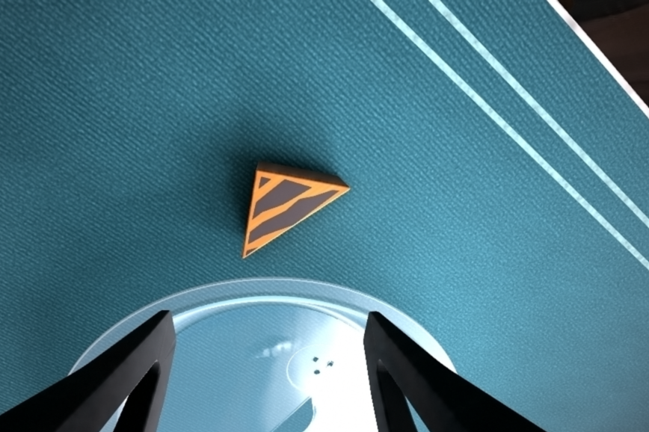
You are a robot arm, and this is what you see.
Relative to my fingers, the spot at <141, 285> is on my left.
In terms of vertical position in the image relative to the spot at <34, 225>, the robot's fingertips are further down.
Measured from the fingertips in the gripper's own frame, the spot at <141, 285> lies 0.07 metres left, 0.04 metres down and 0.07 metres forward.
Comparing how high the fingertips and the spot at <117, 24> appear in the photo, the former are lower.
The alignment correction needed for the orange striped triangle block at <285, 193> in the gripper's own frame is 0.01 metres right and 0.02 metres up.
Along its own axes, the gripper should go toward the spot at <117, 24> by 0.06 metres left and 0.09 metres up.
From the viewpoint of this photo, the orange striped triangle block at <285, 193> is 0.14 metres away.
